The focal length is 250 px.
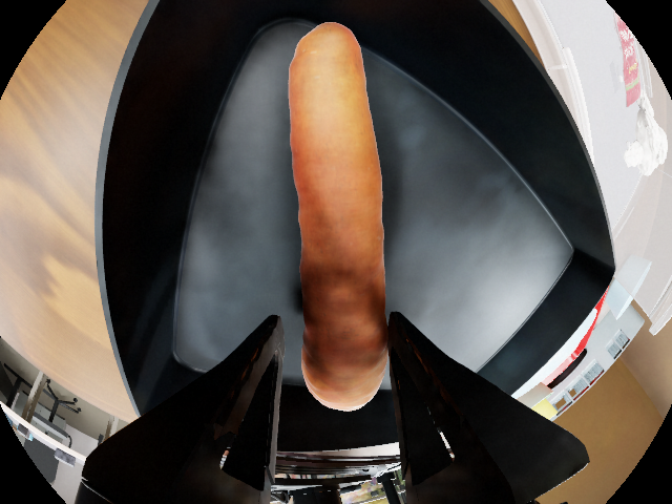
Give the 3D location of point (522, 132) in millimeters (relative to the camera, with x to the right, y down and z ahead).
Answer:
(62, -40, 62)

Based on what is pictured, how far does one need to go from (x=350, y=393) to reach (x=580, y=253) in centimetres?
20.1

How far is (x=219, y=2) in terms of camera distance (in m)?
0.029

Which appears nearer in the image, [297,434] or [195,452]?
[195,452]

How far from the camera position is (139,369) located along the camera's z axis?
66mm

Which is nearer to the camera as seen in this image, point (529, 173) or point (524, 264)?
point (529, 173)

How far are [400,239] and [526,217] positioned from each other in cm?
7.9

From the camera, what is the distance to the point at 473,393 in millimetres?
42

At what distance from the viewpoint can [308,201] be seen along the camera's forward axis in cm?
6.4

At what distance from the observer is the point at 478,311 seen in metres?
0.143

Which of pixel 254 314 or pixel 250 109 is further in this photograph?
pixel 254 314

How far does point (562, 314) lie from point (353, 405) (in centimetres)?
18.6

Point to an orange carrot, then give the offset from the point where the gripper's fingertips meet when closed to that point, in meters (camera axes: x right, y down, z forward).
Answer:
[331, 341], offset (-0.001, 0.000, -0.014)

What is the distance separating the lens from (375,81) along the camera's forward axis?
6.7 cm

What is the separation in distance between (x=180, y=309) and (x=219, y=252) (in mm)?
38

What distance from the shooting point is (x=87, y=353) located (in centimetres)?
10.3

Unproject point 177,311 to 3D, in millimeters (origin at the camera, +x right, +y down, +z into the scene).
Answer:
(-71, 27, 97)

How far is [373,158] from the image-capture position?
0.060 meters
